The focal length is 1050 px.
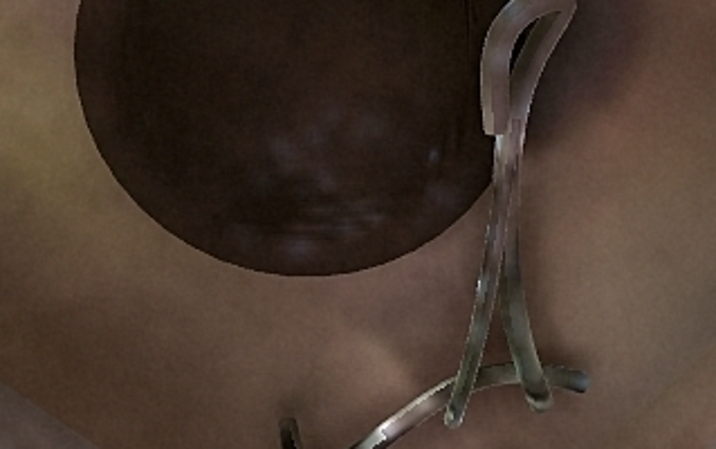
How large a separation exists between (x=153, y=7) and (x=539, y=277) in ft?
0.37

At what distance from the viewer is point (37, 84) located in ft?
0.78

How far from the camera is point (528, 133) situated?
9.41 inches

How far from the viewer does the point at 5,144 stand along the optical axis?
24.3 centimetres

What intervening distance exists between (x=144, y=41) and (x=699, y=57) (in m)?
0.13

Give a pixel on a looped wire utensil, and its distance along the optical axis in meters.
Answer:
[517,88], 0.224 meters

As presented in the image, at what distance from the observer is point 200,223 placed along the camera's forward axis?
0.825ft

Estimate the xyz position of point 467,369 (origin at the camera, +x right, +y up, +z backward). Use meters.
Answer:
(0.024, -0.032, -0.234)

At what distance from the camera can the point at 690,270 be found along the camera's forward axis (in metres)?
0.25

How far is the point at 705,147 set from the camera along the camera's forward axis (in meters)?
0.24

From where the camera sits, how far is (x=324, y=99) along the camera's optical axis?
0.839ft

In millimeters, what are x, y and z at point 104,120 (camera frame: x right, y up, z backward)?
(-58, 24, -241)

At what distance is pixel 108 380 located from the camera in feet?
0.87
